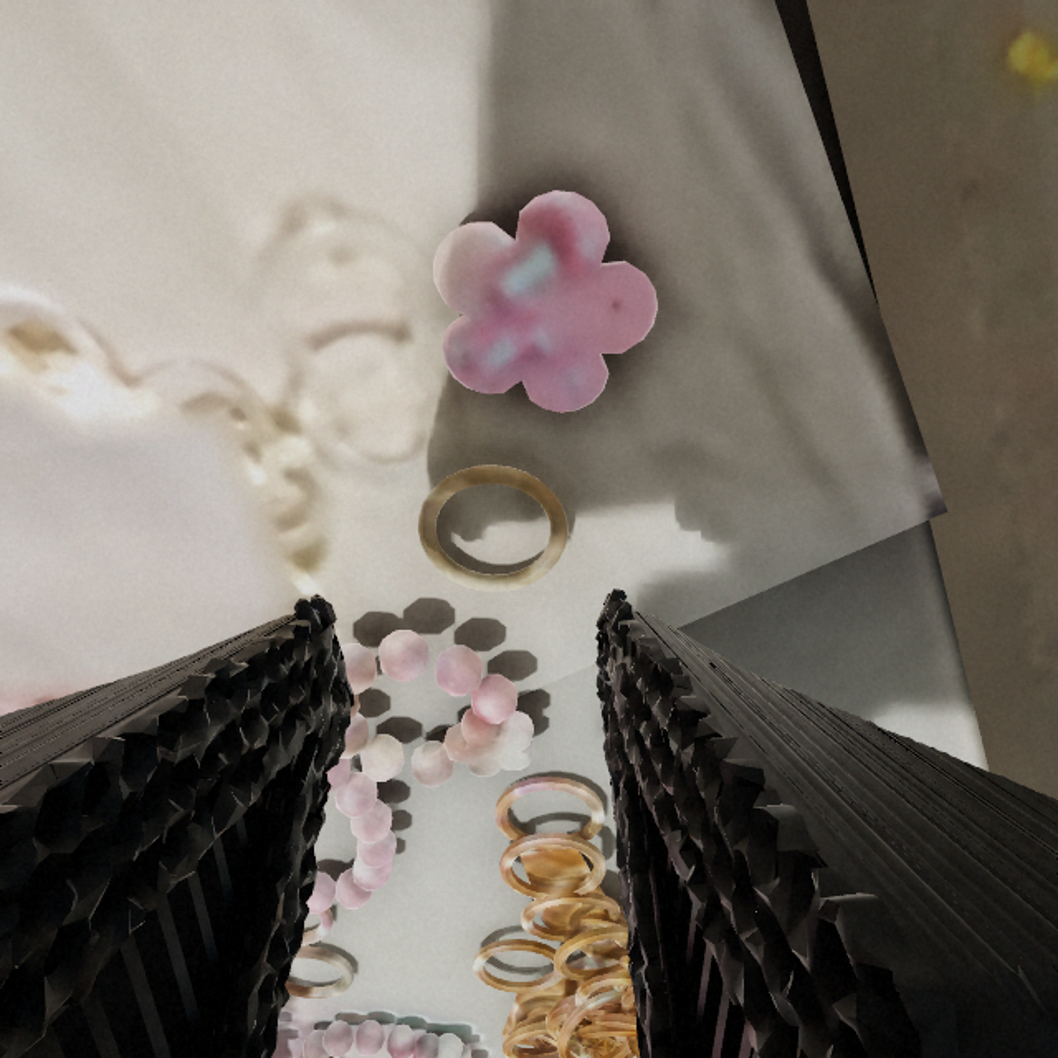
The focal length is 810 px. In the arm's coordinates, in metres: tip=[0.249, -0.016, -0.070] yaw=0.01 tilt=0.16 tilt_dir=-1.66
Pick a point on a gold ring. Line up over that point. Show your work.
Gold ring: at (453, 480)
Where the gripper would land: (487, 534)
Gap right in the image ≈ -0.004 m
Gap up in the image ≈ 0.012 m
Image right, in the arm's axes = (cos(yaw), sin(yaw)) = (cos(0.01), sin(0.01)) = (1.000, 0.010)
Image up, in the arm's axes = (-sin(yaw), cos(yaw)) = (-0.010, 1.000)
Move = gap right · image right + gap up · image up = -0.004 · (1.000, 0.010) + 0.012 · (-0.010, 1.000) = (-0.004, 0.012) m
Target = tip + move = (0.249, -0.016) + (-0.004, 0.012) = (0.245, -0.004) m
Distance to move = √((-0.004)² + 0.012²) = 0.013 m
Lined up before moving (within 0.02 m)? 0.013 < 0.02, so yes
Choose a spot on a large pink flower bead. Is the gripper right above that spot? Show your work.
Large pink flower bead: at (518, 288)
Where the gripper would land: (487, 534)
Gap right in the image ≈ 0.005 m
Gap up in the image ≈ 0.041 m
Image right, in the arm's axes = (cos(yaw), sin(yaw)) = (cos(0.01), sin(0.01)) = (1.000, 0.010)
Image up, in the arm's axes = (-sin(yaw), cos(yaw)) = (-0.010, 1.000)
Move = gap right · image right + gap up · image up = 0.005 · (1.000, 0.010) + 0.041 · (-0.010, 1.000) = (0.005, 0.041) m
Target = tip + move = (0.249, -0.016) + (0.005, 0.041) = (0.254, 0.025) m
Distance to move = √(0.005² + 0.041²) = 0.041 m
Lined up (within 0.02 m)? 0.041 ≥ 0.02, so no
